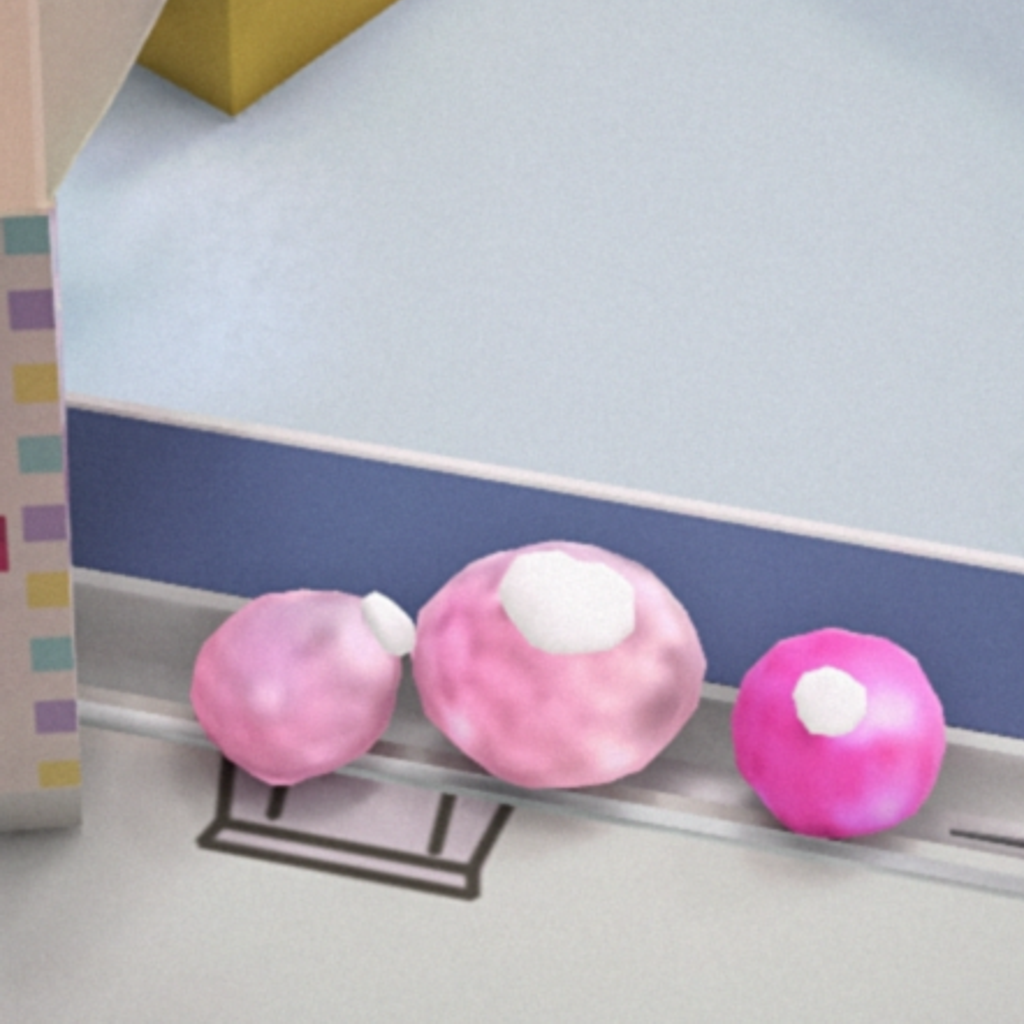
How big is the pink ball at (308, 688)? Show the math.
Actual span ≈ 2.5 cm
Endpoints: (192, 688), (397, 688)
Span in pixels = 397 − 192 = 205 px
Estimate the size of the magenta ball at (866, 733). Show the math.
Actual span ≈ 2.6 cm
Endpoints: (732, 733), (944, 733)
Span in pixels = 944 − 732 = 212 px
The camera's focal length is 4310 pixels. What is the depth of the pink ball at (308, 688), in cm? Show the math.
Distance = focal length × actual span ÷ span in pixels = 4310 × 2.5 ÷ 205 = 52.6 cm
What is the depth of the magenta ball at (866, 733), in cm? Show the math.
Distance = focal length × actual span ÷ span in pixels = 4310 × 2.6 ÷ 212 = 52.9 cm
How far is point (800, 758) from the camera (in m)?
0.516
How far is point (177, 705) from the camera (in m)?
0.536
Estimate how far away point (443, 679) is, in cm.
52.2
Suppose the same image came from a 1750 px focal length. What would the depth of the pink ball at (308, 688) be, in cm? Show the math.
Distance = focal length × actual span ÷ span in pixels = 1750 × 2.5 ÷ 205 = 21.3 cm
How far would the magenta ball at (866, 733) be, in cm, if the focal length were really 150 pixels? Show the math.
Distance = focal length × actual span ÷ span in pixels = 150 × 2.6 ÷ 212 = 1.8 cm
